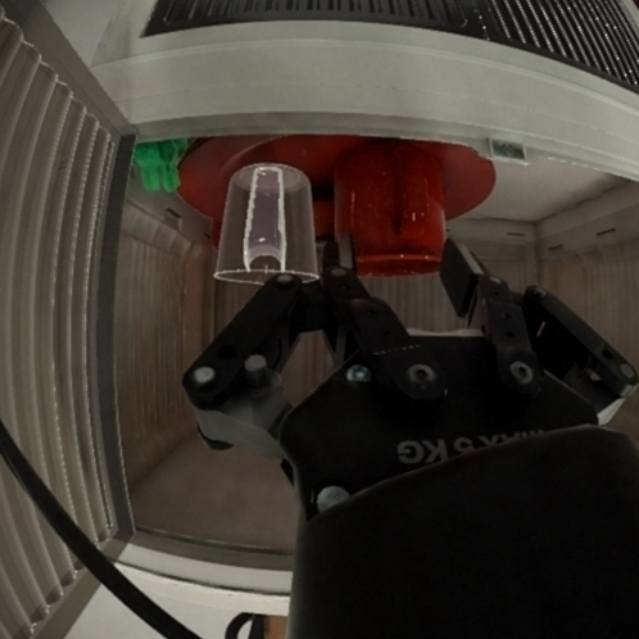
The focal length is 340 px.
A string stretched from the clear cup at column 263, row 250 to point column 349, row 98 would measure 0.12 m.
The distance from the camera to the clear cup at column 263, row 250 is 0.22 m.
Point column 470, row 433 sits 0.07 m from the camera.
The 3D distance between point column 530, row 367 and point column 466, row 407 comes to 0.02 m.
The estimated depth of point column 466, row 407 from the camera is 0.07 m.
